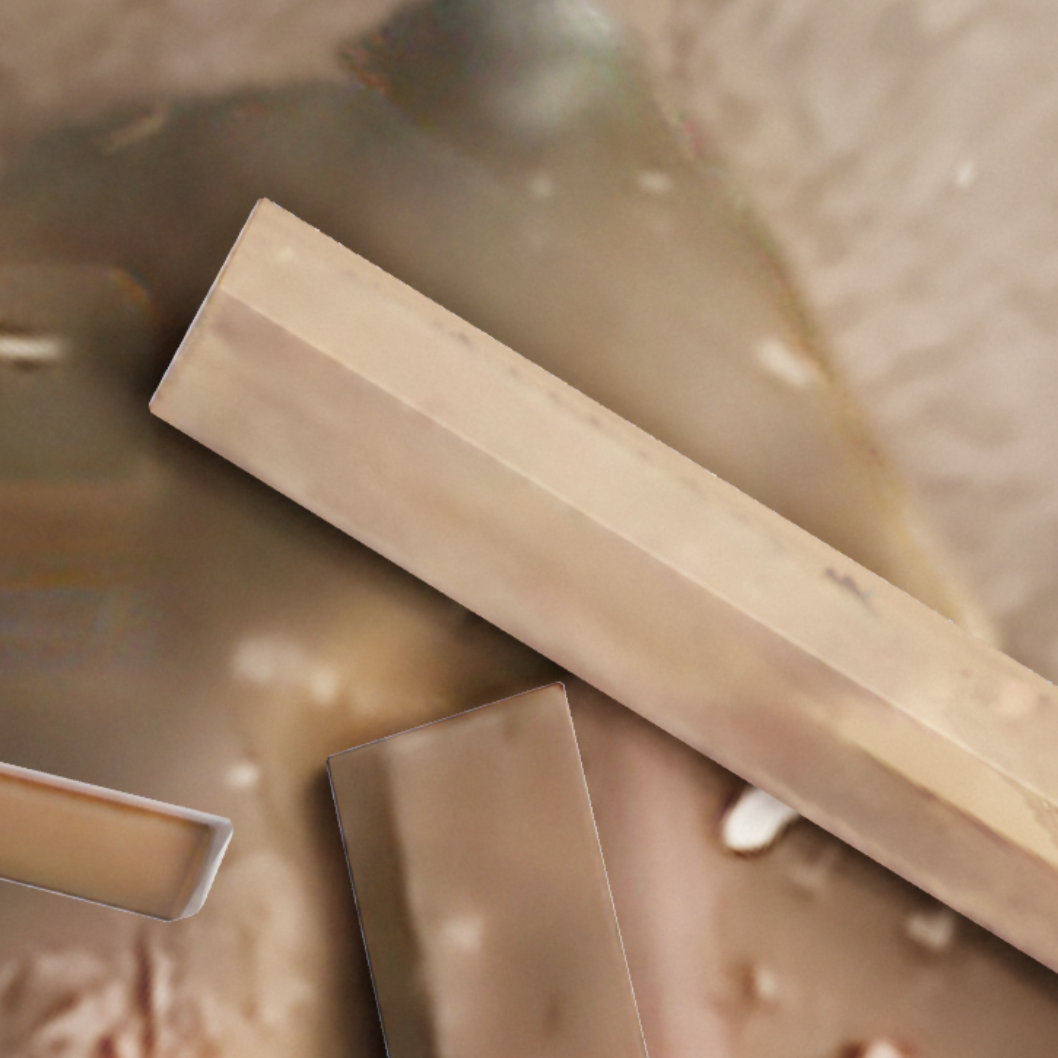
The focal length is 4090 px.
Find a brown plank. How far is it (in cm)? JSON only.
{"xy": [502, 876], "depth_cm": 94.3}
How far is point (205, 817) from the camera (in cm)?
87.5
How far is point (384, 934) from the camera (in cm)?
94.9
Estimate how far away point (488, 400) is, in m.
0.927
